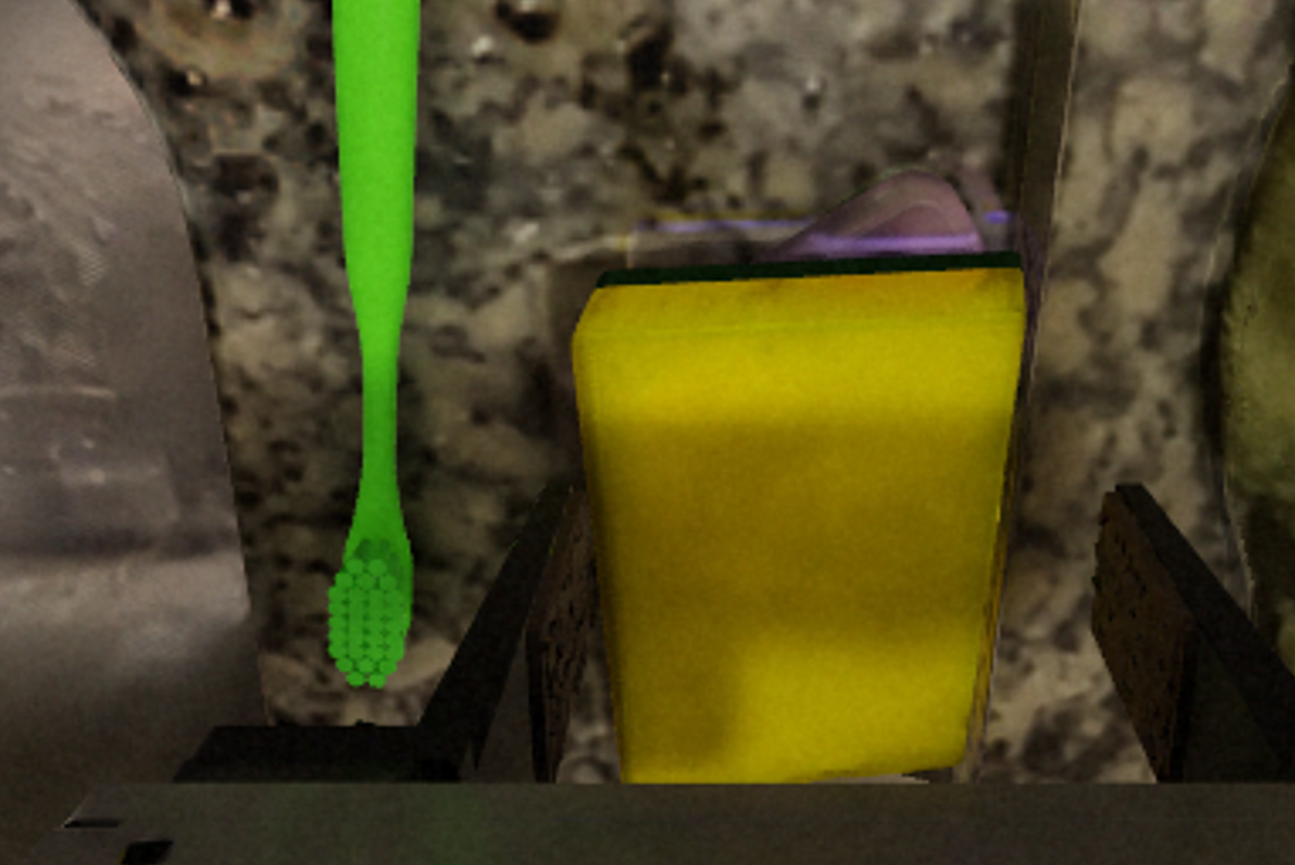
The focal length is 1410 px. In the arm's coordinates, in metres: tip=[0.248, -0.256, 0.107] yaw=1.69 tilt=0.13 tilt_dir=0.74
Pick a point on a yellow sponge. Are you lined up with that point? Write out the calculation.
Yellow sponge: pixel (727, 479)
Spot straight below the gripper: (826, 488)
Offset right in the image: about -0.017 m
Offset up in the image: about 0.003 m
Image right, in the arm's axes = (cos(yaw), sin(yaw)) = (cos(1.69), sin(1.69)) = (-0.119, 0.993)
Image up, in the arm's axes = (-sin(yaw), cos(yaw)) = (-0.993, -0.119)
Move = offset right * image right + offset up * image up = -0.017 * (-0.119, 0.993) + 0.003 * (-0.993, -0.119) = (-0.001, -0.017) m
Goal = tip + move = (0.248, -0.256) + (-0.001, -0.017) = (0.247, -0.273) m
Distance to move = sqrt((-0.001)^2 + (-0.017)^2) = 0.017 m
Lined up (within 0.02 m)? 0.017 < 0.02, so yes
